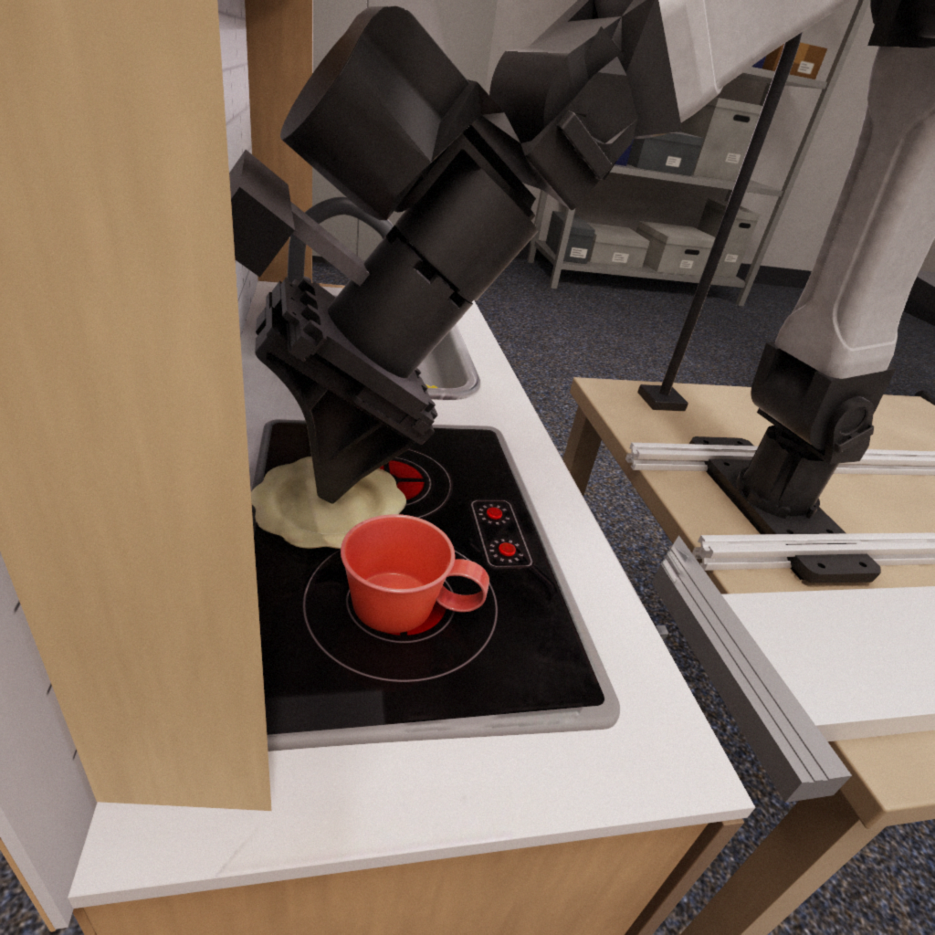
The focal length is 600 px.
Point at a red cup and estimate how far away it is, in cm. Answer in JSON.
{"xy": [381, 589], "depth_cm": 28.5}
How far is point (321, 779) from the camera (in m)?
0.250
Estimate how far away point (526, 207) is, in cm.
29.1
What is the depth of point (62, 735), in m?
0.199
